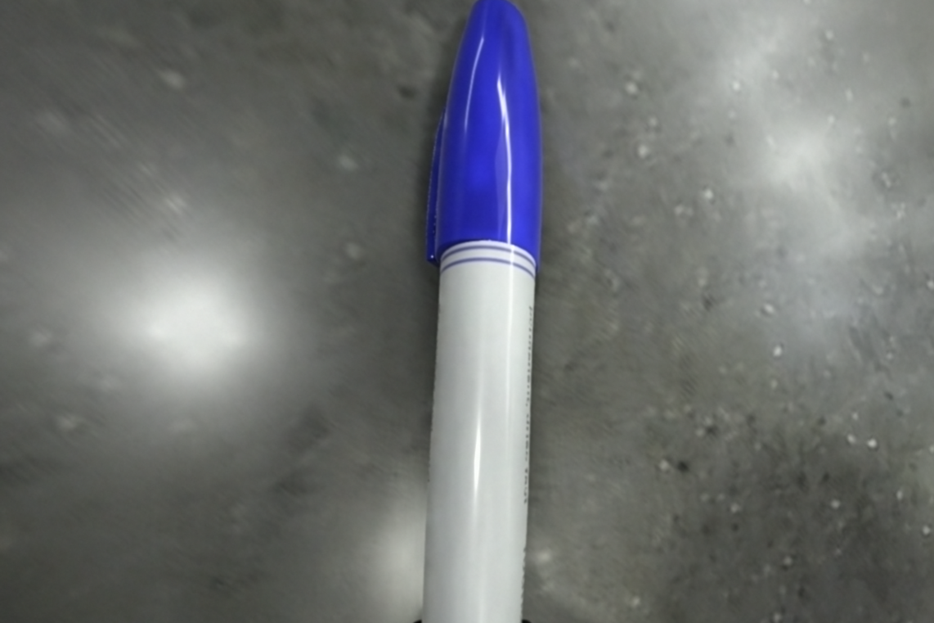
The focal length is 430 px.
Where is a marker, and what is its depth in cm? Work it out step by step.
Location: (469, 383)
Edge pixels: (424, 551), (525, 556)
Size in the image = sqrt((525 - 424)^2 + (556 - 551)^2) = 101 px
Physical size: about 1.5 cm
Distance = focal length * physical size / size in the image = 430 * 1.5 / 101 = 6.4 cm
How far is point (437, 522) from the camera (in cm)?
6.3
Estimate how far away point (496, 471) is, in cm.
6.3
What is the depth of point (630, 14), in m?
0.110
